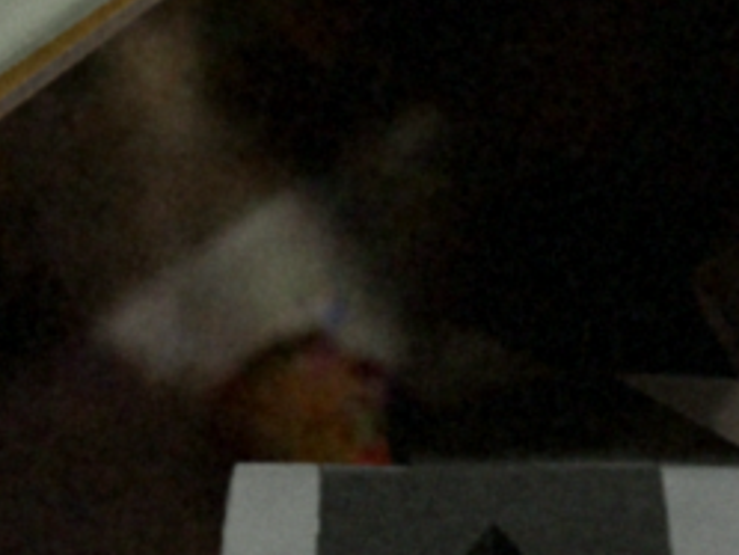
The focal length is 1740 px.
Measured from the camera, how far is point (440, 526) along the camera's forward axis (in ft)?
0.30

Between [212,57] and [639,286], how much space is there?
0.29 m

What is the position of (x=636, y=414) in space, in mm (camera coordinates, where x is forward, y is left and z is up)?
(930, -144, -73)

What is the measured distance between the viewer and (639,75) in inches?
40.42

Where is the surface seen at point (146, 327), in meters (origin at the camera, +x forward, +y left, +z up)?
(0.998, 0.127, -0.029)

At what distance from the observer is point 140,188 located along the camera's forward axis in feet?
3.25

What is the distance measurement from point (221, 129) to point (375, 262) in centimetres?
11.7

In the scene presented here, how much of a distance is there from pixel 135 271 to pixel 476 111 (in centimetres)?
21.8

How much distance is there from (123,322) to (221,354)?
0.193ft

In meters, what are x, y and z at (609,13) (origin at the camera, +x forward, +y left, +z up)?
(1.020, -0.141, 0.155)

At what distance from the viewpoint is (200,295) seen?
1.00 meters

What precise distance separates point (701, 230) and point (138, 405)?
1.151ft

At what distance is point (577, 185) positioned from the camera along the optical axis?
1.03 m

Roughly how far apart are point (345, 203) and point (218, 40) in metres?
0.12

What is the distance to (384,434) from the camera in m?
1.02

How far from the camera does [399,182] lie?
3.318ft

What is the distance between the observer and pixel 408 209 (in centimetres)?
101.4

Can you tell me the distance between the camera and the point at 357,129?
1.00m
